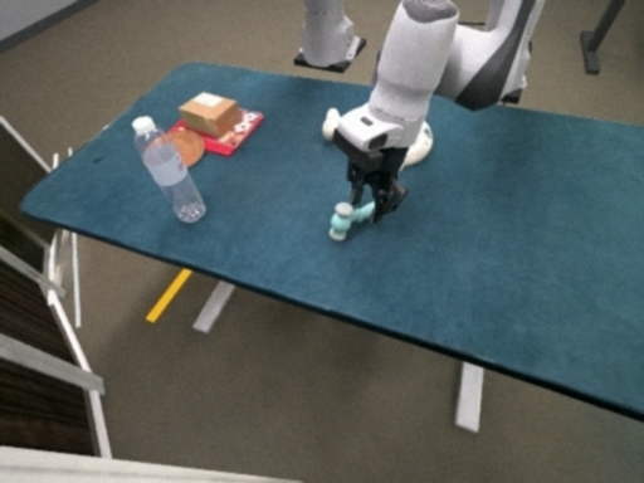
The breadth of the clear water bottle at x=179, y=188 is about 6 centimetres.
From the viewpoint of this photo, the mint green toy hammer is 60 centimetres away.
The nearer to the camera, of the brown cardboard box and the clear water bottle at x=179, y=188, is the clear water bottle.
